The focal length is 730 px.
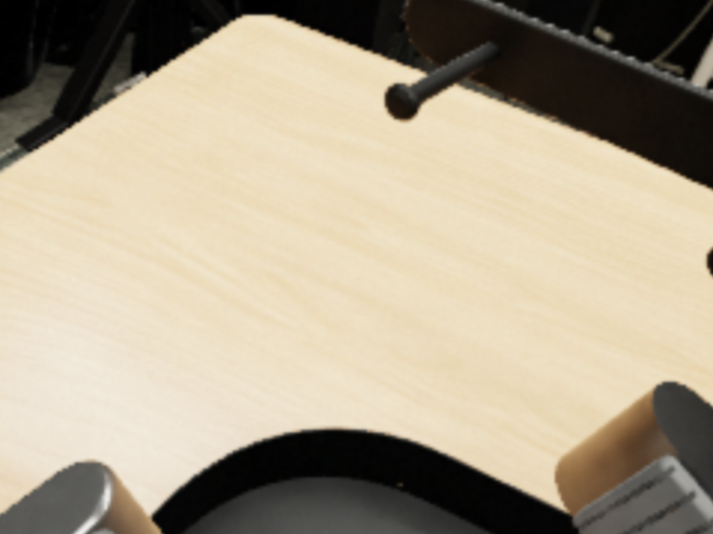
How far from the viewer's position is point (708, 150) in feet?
0.49

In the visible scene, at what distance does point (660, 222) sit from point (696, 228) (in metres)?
0.02

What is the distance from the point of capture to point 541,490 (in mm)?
302

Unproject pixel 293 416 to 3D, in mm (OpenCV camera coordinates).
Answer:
(-24, 59, 308)

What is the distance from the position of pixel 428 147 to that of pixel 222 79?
142 millimetres

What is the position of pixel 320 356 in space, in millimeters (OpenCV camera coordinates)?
(-15, 38, 330)

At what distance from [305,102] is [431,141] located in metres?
0.09

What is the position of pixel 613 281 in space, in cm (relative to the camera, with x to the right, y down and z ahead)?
(14.1, 0.6, 39.5)

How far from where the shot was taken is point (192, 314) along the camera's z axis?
0.34 m

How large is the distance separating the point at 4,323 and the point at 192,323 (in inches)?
3.00

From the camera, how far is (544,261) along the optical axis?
0.40 m

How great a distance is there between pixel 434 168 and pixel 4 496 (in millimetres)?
280

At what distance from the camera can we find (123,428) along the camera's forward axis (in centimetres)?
29.3

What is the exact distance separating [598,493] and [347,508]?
0.19 metres

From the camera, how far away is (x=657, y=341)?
0.37 m

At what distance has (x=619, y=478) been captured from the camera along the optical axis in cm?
10.3

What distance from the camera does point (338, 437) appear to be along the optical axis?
271 millimetres

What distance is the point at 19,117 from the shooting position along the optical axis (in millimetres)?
1446
